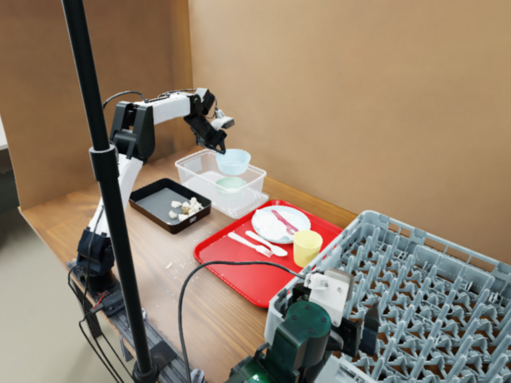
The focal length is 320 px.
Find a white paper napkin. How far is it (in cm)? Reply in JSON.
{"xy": [266, 226], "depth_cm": 100.7}
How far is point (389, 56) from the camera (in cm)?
87.2
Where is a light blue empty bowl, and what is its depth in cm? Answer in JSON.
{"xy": [233, 163], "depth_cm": 116.4}
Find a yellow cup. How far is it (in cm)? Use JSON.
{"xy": [305, 246], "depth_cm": 92.3}
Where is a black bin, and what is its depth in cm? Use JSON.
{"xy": [160, 195], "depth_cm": 122.3}
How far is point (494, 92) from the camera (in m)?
0.74
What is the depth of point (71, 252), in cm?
96.1
